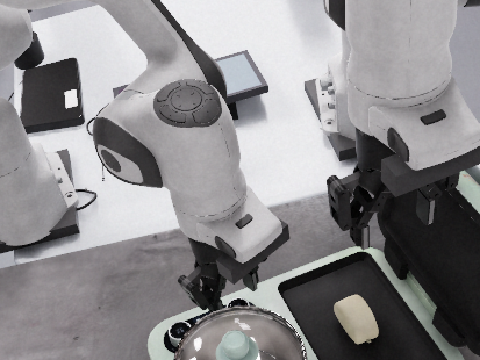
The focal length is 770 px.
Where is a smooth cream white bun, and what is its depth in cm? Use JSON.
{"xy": [351, 311], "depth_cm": 97.7}
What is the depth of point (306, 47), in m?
1.482
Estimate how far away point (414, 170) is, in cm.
65.7
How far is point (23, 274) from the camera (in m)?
1.271
